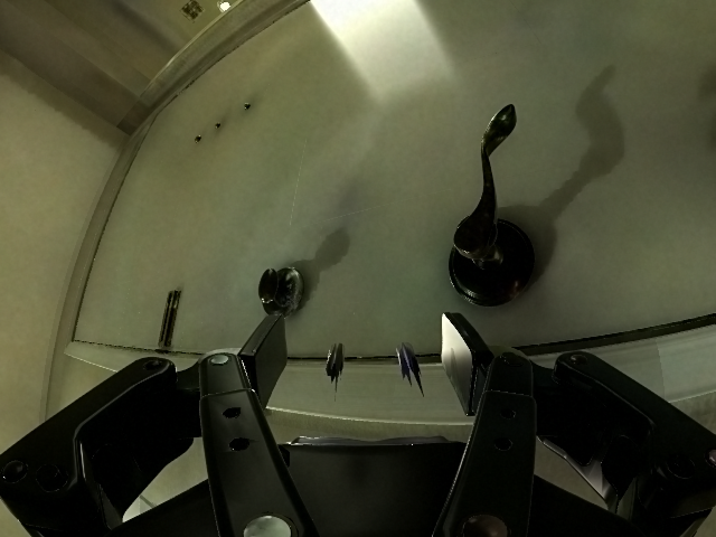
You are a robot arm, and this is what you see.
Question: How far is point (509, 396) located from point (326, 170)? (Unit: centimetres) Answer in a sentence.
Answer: Point (509, 396) and point (326, 170) sit about 34.6 cm from each other.

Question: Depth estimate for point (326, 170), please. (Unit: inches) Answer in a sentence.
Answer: Point (326, 170) lies at roughly 14.5 in from the camera.

